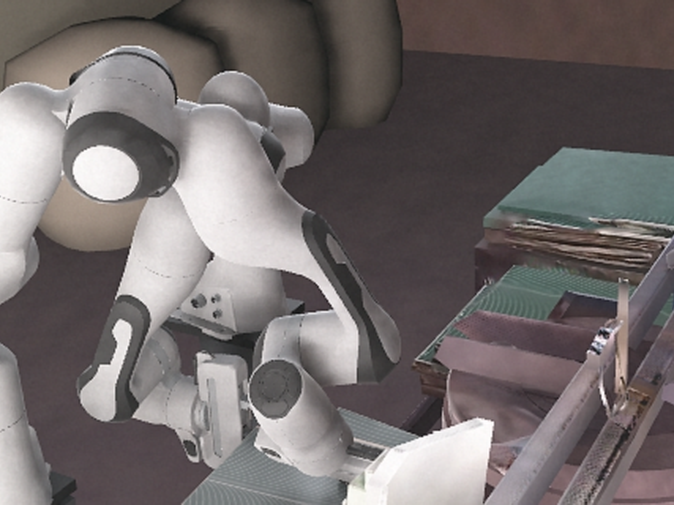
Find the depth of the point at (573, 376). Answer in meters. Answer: 1.03 m
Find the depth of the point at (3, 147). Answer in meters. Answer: 1.15 m
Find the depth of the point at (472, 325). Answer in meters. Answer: 1.15 m
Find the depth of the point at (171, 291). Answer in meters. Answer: 1.50 m
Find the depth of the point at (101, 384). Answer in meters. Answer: 1.59 m
